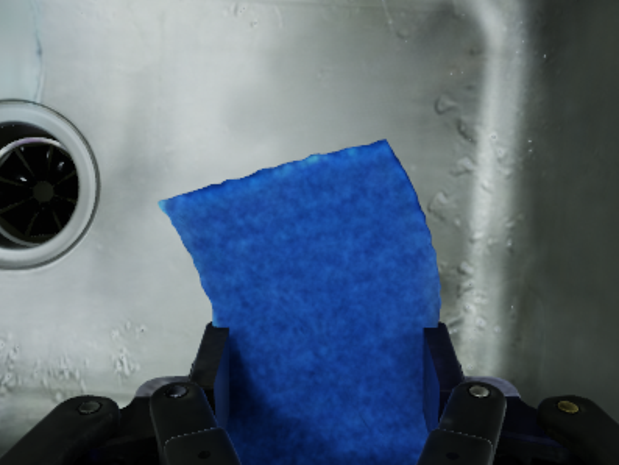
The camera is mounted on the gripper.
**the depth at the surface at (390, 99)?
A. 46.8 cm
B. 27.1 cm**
A.

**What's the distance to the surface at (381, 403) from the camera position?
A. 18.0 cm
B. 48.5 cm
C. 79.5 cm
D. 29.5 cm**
A.

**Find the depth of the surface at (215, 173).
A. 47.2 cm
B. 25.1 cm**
A.

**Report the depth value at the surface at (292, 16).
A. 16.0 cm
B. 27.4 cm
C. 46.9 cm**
C.

